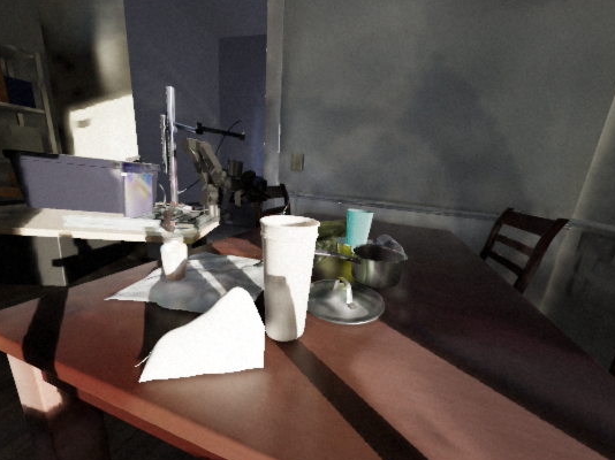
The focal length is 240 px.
Distance (the surface at (372, 142), the plastic cup at (362, 222)) ... 1.013 meters
the plastic cup at (362, 222) depth beyond the white cloth at (234, 350) ... 0.420 meters
the surface at (581, 324)-the tall white container at (288, 274) closer to camera ... the tall white container at (288, 274)
depth reading for the surface at (379, 155) ... 1.551 meters
the steel lid at (341, 308) z distance from camera ... 0.480 meters
the surface at (382, 39) depth from viewpoint ... 1.435 meters
farther from lens, the surface at (372, 142) or the surface at (275, 235) ... the surface at (372, 142)
the surface at (434, 376) observed depth ... 0.326 meters
